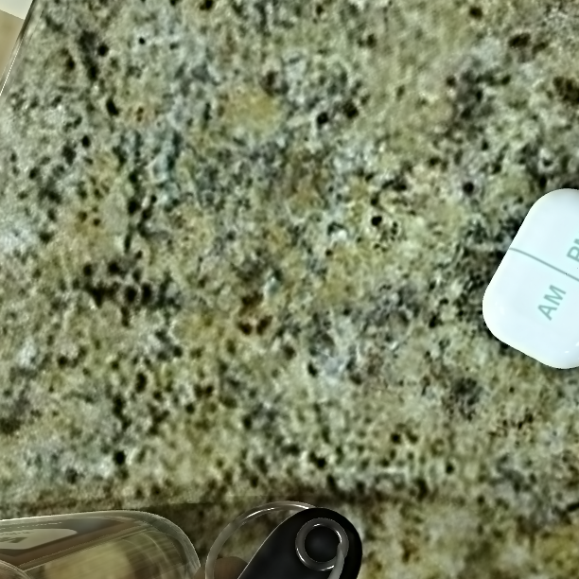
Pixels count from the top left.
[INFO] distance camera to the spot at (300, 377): 36.3 cm.
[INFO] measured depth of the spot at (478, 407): 34.5 cm.
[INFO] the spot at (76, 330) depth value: 38.8 cm.
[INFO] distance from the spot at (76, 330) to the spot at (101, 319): 1.2 cm.
